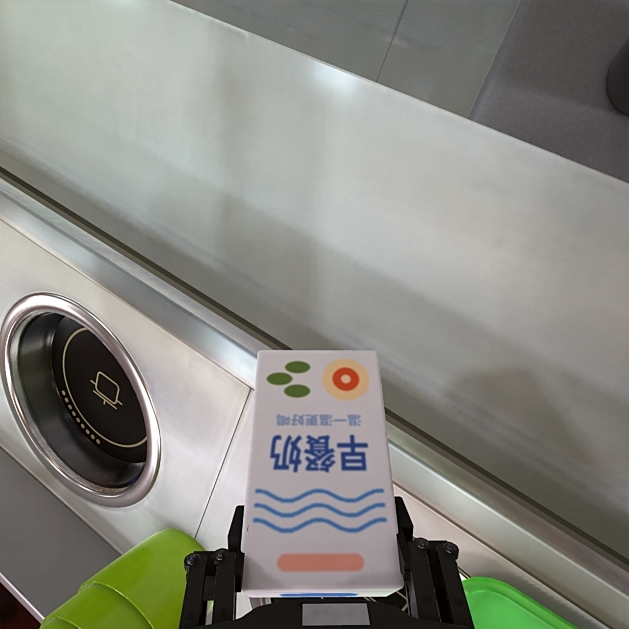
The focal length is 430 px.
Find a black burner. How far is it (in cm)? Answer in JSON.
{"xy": [36, 414], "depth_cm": 49.7}
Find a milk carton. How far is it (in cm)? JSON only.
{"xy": [334, 532], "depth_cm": 16.8}
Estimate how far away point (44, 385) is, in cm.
50.8
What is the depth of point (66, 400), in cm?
51.5
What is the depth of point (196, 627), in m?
0.126
